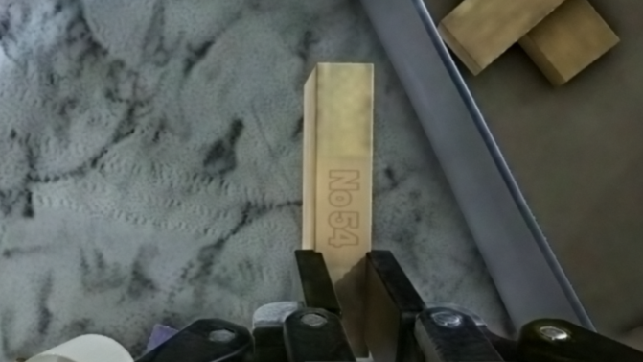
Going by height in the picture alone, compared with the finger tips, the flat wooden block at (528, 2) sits higher.
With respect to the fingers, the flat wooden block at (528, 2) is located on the right.
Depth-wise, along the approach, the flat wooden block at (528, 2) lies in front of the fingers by 11 cm.
